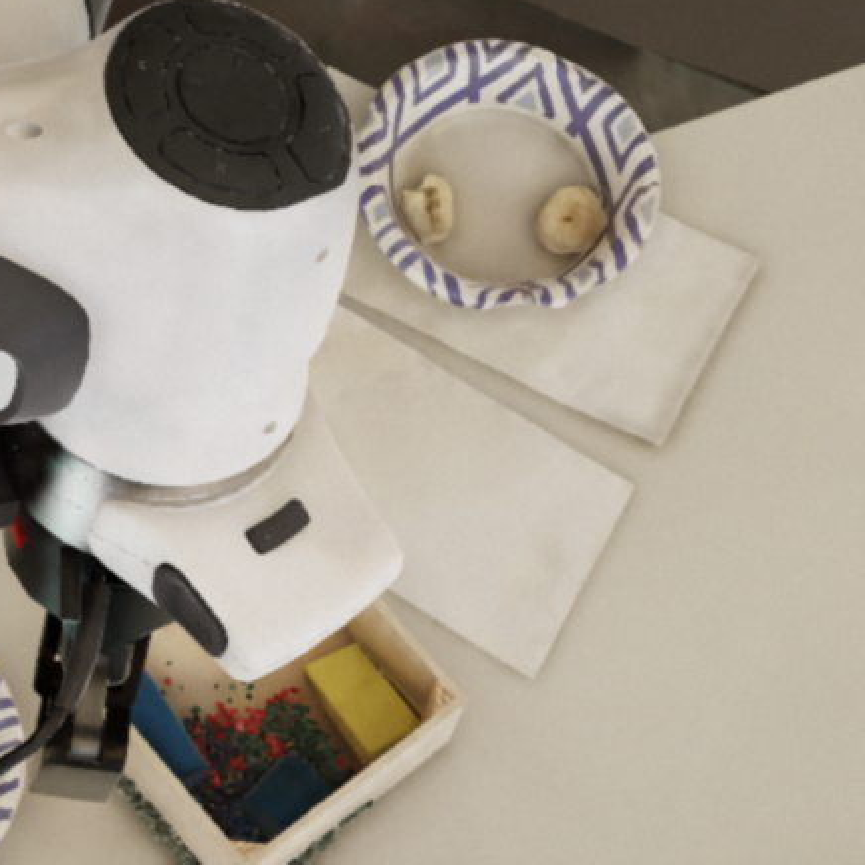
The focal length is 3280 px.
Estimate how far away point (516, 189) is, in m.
1.657
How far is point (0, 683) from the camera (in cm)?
149.5
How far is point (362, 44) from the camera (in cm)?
182.1
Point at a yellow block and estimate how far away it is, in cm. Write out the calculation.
Position in the image: (373, 725)
Endpoints: (331, 719), (386, 680)
Size in the image = sqrt((386 - 331)^2 + (719 - 680)^2) = 67 px
Actual size ≈ 3.2 cm
Depth = focal length * actual size / size in the image = 3280 * 3.2 / 67 = 156.7 cm
